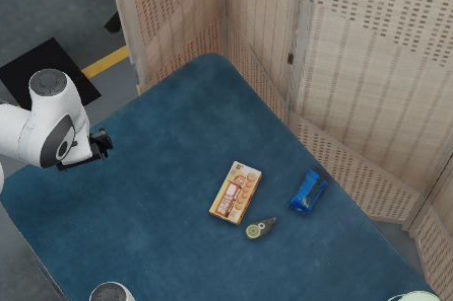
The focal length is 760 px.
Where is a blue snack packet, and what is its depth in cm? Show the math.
Position in the image: (303, 200)
Opposite edges: (297, 210), (319, 175)
Size in pixels = √((319 - 297)² + (210 - 175)²) = 41 px
True size ≈ 10.4 cm
Depth = focal length · true size / size in pixels = 760 · 10.4 / 41 = 192.8 cm
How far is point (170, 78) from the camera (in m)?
2.028
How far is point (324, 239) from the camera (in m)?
1.858
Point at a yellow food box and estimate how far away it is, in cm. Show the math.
Position in the image: (240, 181)
Opposite edges: (222, 186), (250, 199)
Size in pixels = √((250 - 222)² + (199 - 186)²) = 31 px
True size ≈ 7.8 cm
Depth = focal length · true size / size in pixels = 760 · 7.8 / 31 = 191.2 cm
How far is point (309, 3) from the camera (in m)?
1.704
